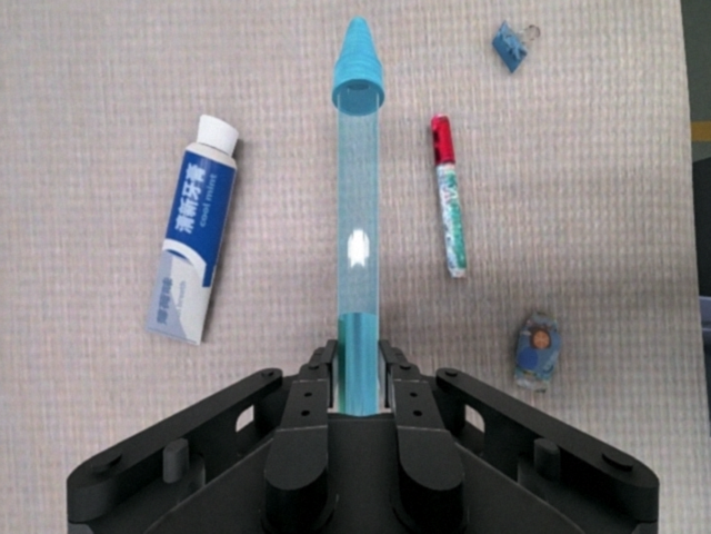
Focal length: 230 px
<question>In the actual world, point (29, 458) is how far from the blue binder clip at (504, 41) (meters)? Answer in a sentence.</question>
<answer>Between point (29, 458) and the blue binder clip at (504, 41), the distance is 0.587 metres.</answer>
<question>the blue binder clip at (504, 41) further than 0.5 metres from cam
Yes or no?</question>
<answer>No.</answer>
<question>I'm wondering how far point (198, 397) is from point (396, 218). I need it in meters. Answer in a sentence.</question>
<answer>The distance from point (396, 218) to point (198, 397) is 0.252 metres.</answer>
<question>Ranking point (402, 369) and point (29, 458) by distance from the camera, which comes out farther? Answer in a sentence.</question>
<answer>Seen from the camera, of point (402, 369) and point (29, 458) the further one is point (29, 458).</answer>
<question>What's the camera's distance to point (620, 346) (meters)? Answer in a sentence.</question>
<answer>The photo places point (620, 346) at a depth of 0.215 metres.</answer>
<question>Between point (329, 450) and point (198, 397), which is further from where the shot was taken? Answer in a sentence.</question>
<answer>Of point (198, 397) and point (329, 450), the camera is farther from point (198, 397).</answer>
<question>Depth of point (639, 406) from the viewer (meters)? Answer in a sentence.</question>
<answer>Point (639, 406) has a depth from the camera of 0.214 metres.</answer>
<question>distance camera point (396, 218)
I need it in meters. Answer in a sentence.</question>
<answer>Seen from the camera, point (396, 218) lies at a depth of 0.217 metres.</answer>
